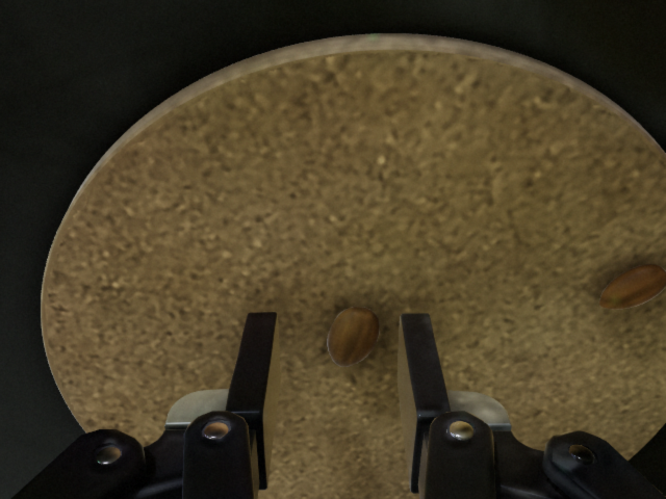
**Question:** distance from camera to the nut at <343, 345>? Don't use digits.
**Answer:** One hundred eighty-four millimetres.

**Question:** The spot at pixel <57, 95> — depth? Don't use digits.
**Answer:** One hundred sixty-one millimetres.

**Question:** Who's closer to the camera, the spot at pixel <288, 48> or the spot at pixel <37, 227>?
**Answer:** The spot at pixel <288, 48>.

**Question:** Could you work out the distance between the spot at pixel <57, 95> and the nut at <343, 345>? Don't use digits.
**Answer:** Ninety-one millimetres.

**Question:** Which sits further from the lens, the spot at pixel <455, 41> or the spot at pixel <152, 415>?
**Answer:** The spot at pixel <152, 415>.

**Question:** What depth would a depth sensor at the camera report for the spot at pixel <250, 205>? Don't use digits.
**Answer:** One hundred sixty-seven millimetres.

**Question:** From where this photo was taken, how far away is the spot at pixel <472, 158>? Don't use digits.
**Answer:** One hundred sixty millimetres.

